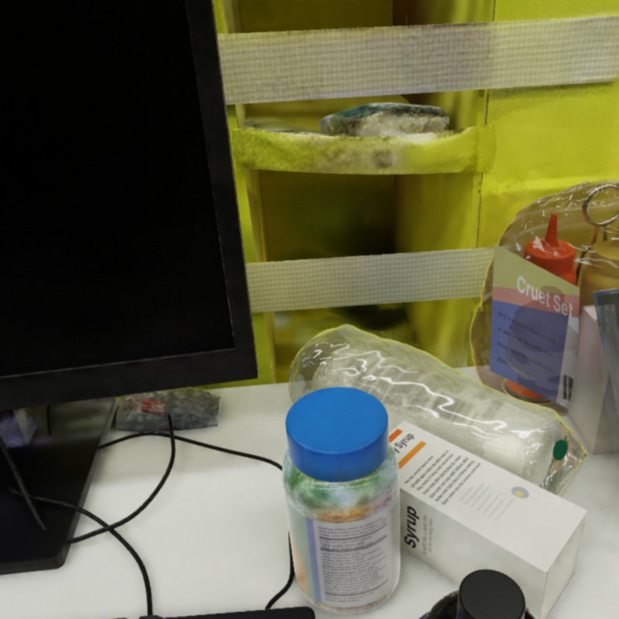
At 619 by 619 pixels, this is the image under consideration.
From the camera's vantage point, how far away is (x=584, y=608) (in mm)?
381

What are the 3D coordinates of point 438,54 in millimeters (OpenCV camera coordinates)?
(103, -204, 485)

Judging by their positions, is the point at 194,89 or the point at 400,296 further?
the point at 400,296

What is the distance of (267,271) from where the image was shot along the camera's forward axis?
569mm

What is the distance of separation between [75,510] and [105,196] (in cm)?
25.7

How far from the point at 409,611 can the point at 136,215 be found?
0.301 m

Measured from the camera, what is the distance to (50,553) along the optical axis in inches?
17.13

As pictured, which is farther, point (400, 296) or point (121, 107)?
point (400, 296)

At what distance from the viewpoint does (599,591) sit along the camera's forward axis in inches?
15.39

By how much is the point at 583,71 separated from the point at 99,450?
0.521 metres

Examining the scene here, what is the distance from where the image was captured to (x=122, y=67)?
1.058 feet

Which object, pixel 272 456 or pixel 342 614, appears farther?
pixel 272 456

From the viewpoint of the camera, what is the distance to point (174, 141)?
1.131 feet

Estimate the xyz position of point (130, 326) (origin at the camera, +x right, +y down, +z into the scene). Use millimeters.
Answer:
(-118, 11, 399)

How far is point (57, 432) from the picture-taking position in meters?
0.553

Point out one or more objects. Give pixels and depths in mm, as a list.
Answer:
- black cable (139,561): 432 mm

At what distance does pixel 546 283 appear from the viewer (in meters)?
0.482

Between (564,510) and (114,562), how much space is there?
0.310m
